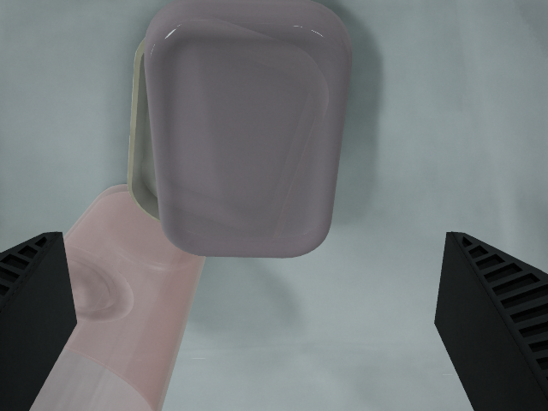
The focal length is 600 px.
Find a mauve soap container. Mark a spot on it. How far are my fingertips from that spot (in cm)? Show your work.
Where the fingertips would meet: pixel (256, 244), depth: about 16.8 cm
Mauve soap container: pixel (266, 182), depth: about 21.7 cm
Ahead = object depth - fingertip depth = 21.7 - 16.8 = 4.9 cm
Right of the fingertips: about 0.2 cm
Down from the fingertips: about -1.9 cm
Total distance = sqrt(ahead^2 + right^2 + down^2) = sqrt(4.9^2 + 0.2^2 + (-1.9)^2) = 5.3 cm
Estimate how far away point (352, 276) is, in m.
0.295
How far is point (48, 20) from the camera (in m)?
0.228
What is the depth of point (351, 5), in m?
0.198
